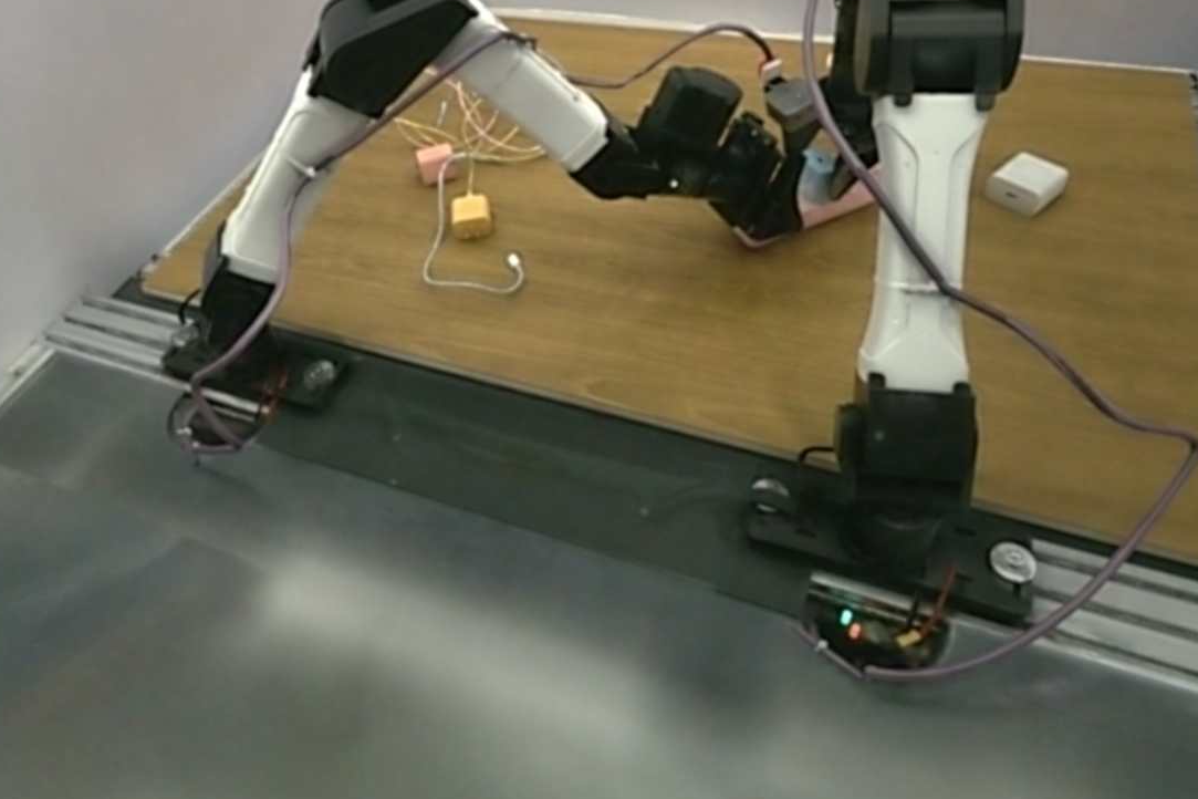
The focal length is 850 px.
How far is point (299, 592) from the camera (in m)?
0.702
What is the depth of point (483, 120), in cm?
117.9
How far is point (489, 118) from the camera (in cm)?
117.9
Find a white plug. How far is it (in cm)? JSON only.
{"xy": [1035, 185], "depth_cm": 89.5}
